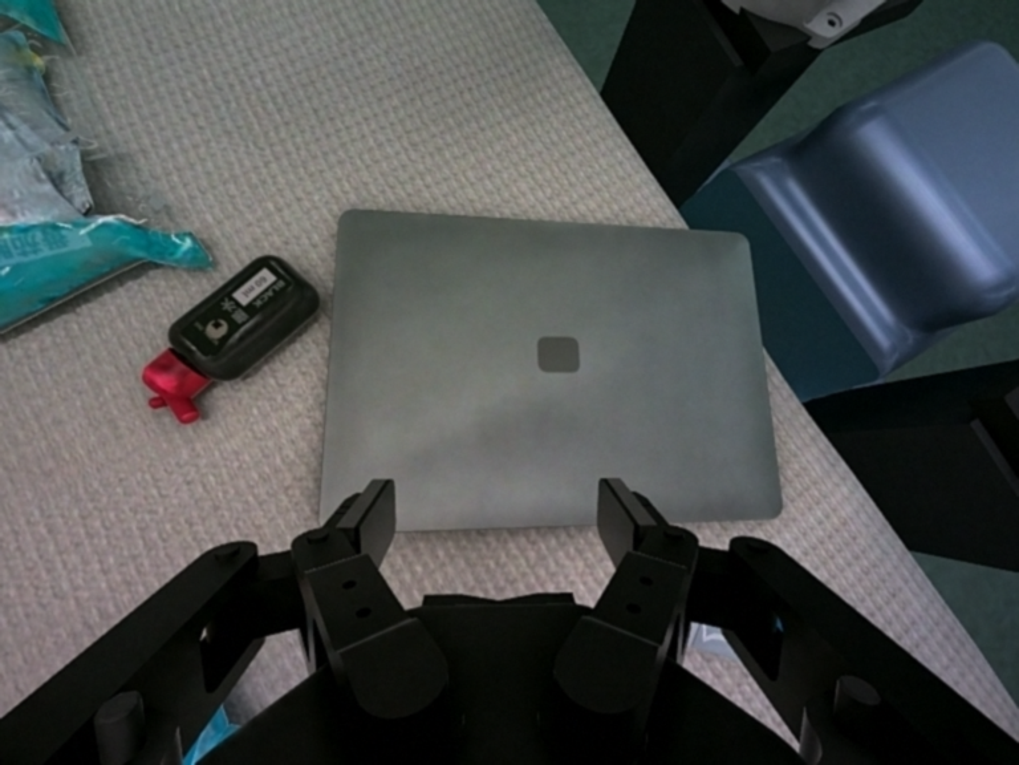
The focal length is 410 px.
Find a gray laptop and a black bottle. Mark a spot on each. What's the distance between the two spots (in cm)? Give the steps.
Gray laptop: pixel (495, 391), depth ≈ 26.8 cm
Black bottle: pixel (236, 307), depth ≈ 24.5 cm
Gap across the image ≈ 16.2 cm
Depth gap = 26.8 - 24.5 = 2.3 cm
Total distance = √(gap across the image² + depth gap²) = √(16.2² + 2.3²) = 16.4 cm
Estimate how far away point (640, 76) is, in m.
0.47
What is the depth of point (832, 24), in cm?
36.1
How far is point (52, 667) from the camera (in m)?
0.23
